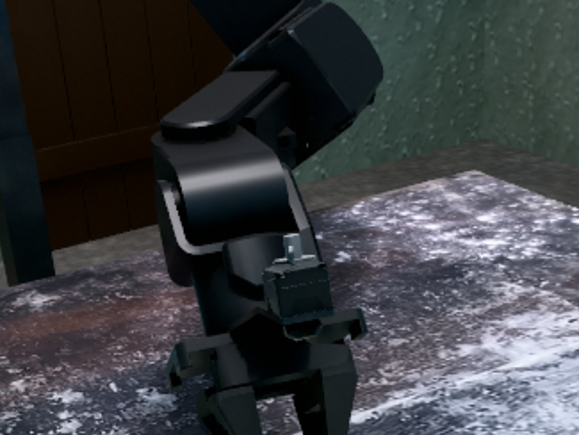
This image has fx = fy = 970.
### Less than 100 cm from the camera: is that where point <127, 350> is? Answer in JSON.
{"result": true}

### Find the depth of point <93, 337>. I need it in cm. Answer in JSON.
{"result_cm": 77.6}

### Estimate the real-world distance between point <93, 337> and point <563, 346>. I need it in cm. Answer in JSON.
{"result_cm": 36.2}

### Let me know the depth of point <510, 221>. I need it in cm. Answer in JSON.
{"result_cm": 95.8}

